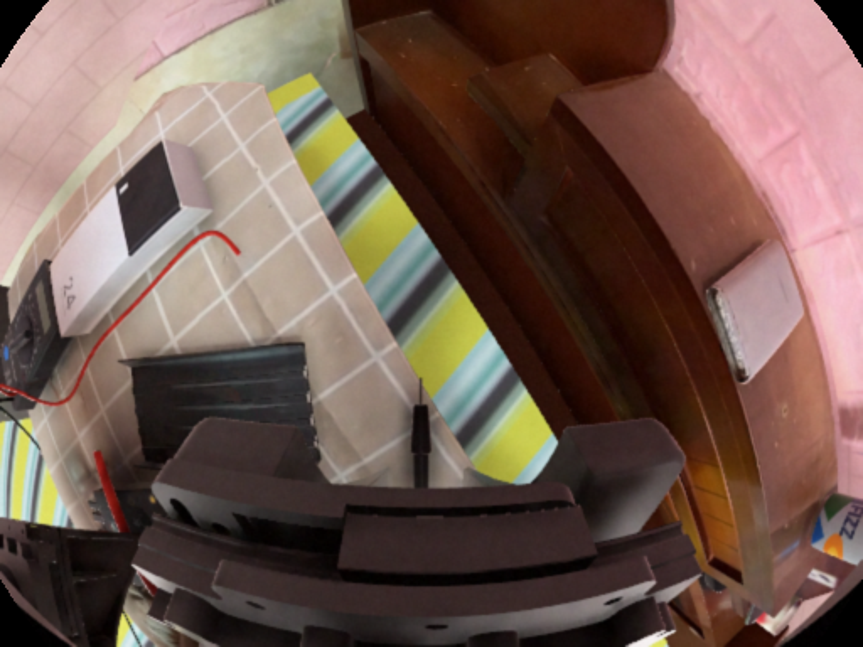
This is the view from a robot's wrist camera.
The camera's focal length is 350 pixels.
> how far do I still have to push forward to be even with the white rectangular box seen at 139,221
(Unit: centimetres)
About 4.6 centimetres along the axis.
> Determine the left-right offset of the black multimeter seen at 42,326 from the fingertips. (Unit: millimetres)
Approximately 279 millimetres left.
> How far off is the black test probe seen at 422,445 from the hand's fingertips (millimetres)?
15 millimetres, roughly.
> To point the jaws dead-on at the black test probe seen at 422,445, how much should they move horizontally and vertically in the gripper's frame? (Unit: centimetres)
It's 0.2 centimetres left and 1.4 centimetres up in the gripper's frame.
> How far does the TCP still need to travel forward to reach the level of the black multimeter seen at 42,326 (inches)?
0.7 inches along the approach axis.
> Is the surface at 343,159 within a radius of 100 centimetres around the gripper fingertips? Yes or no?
yes
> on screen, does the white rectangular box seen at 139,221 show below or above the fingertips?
The white rectangular box seen at 139,221 appears above the fingertips in the picture.
